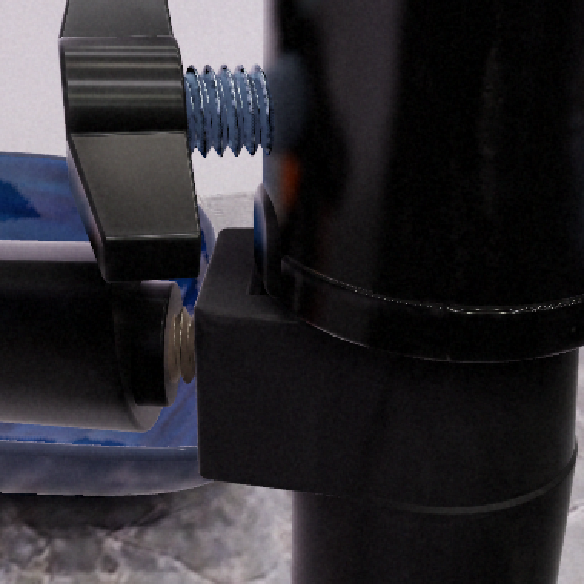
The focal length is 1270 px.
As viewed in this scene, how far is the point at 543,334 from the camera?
80 mm

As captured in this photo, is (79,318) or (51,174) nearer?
(79,318)

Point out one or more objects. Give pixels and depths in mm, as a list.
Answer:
- black phone stand (401, 177): 76 mm

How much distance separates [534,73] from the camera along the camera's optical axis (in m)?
0.072

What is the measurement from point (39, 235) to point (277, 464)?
337 millimetres

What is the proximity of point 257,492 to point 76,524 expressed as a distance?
0.146 feet

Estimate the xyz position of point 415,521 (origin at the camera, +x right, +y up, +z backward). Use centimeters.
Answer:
(0.9, -1.6, -8.9)

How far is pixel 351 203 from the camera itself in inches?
3.07

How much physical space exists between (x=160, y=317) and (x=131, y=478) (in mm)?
203

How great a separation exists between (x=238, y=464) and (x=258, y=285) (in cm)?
1.4

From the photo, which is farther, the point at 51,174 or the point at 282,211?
the point at 51,174

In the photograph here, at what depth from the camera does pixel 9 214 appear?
1.390ft

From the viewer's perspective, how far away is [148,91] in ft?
0.257

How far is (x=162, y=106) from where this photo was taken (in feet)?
0.258

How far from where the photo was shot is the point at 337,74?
7.5cm

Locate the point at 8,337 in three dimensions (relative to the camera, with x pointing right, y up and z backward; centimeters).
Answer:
(-1.9, -0.3, -8.7)

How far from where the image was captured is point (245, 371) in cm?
8.8
